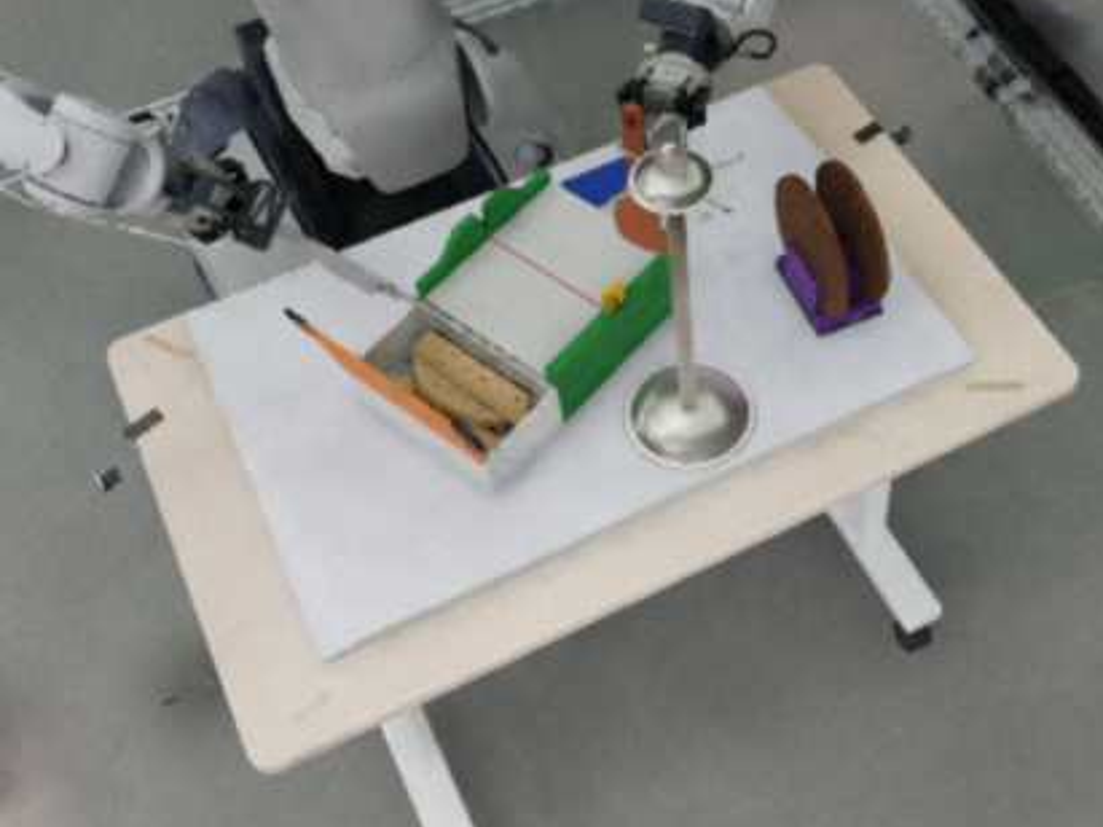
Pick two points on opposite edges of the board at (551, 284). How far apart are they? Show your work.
Actual span ≈ 24.6 cm
Opposite edges: (467, 215), (633, 352)
Span in the image = √((633 − 467)² + (352 − 215)²) = 215 px
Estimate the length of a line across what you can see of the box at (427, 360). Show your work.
Actual span ≈ 13.3 cm
Opposite edges: (386, 420), (454, 322)
Span in the image = √((454 − 386)² + (420 − 322)²) = 119 px
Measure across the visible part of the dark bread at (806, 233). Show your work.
Actual span ≈ 16.9 cm
Opposite edges: (780, 180), (845, 310)
Span in the image = √((845 − 780)² + (310 − 180)²) = 145 px
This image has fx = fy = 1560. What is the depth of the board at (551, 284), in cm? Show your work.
Depth = focal length × actual span / span in the image = 1560 × 24.6 / 215 = 178.5 cm
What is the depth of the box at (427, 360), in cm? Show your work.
Depth = focal length × actual span / span in the image = 1560 × 13.3 / 119 = 174.4 cm
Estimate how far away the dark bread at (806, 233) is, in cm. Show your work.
Depth = focal length × actual span / span in the image = 1560 × 16.9 / 145 = 181.8 cm
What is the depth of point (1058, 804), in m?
2.12
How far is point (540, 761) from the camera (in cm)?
219.0
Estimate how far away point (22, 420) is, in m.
2.58
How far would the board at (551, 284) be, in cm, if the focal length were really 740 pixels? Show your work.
Depth = focal length × actual span / span in the image = 740 × 24.6 / 215 = 84.7 cm
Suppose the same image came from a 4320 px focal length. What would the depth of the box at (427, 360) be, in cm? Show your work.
Depth = focal length × actual span / span in the image = 4320 × 13.3 / 119 = 482.8 cm
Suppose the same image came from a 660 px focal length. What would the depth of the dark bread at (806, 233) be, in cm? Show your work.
Depth = focal length × actual span / span in the image = 660 × 16.9 / 145 = 76.9 cm
